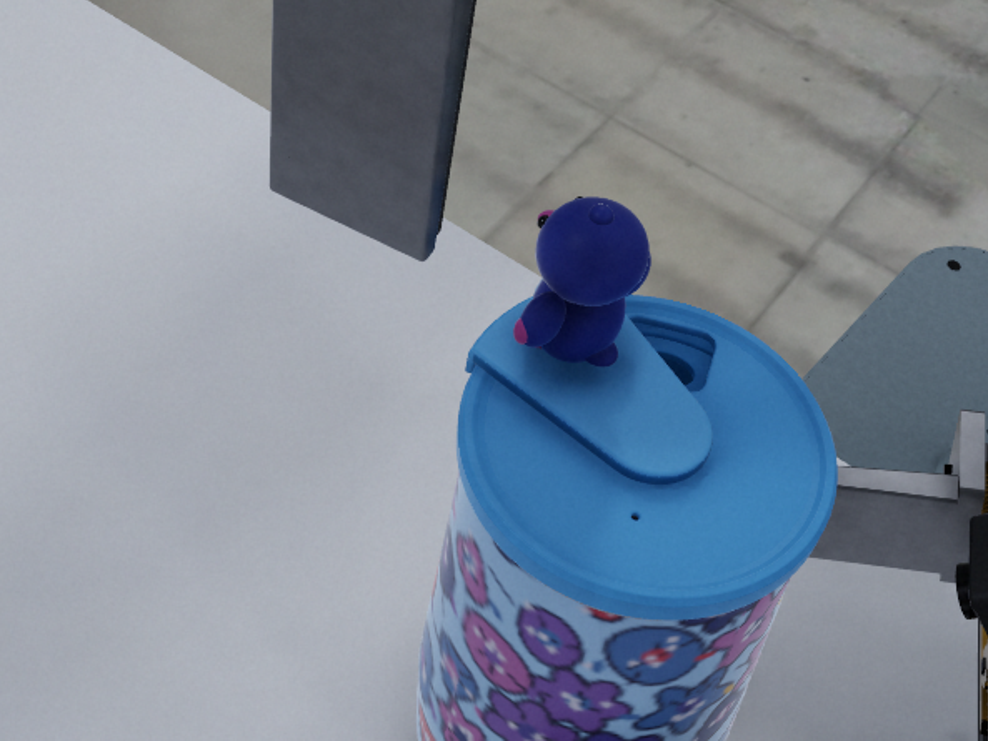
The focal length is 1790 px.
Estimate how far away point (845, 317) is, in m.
1.993
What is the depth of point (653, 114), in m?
2.180
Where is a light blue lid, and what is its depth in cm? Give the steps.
Pixel: (580, 483)
Edge pixels: (501, 316), (779, 587)
Apparent span = sqrt((779 - 501)^2 + (587 - 316)^2) = 388 px
Physical span ≈ 8.1 cm
Depth = focal length * physical span / apparent span = 1790 * 8.1 / 388 = 37.4 cm
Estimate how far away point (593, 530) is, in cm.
34.9
